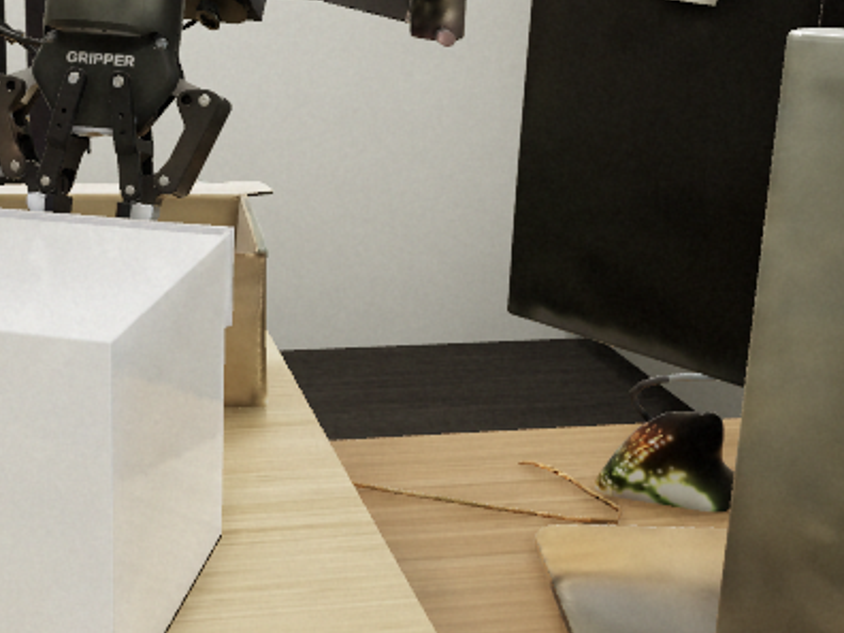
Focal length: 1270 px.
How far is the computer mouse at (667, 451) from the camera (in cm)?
90.5
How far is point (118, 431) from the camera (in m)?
0.488
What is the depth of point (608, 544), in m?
0.830
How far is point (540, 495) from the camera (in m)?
0.918
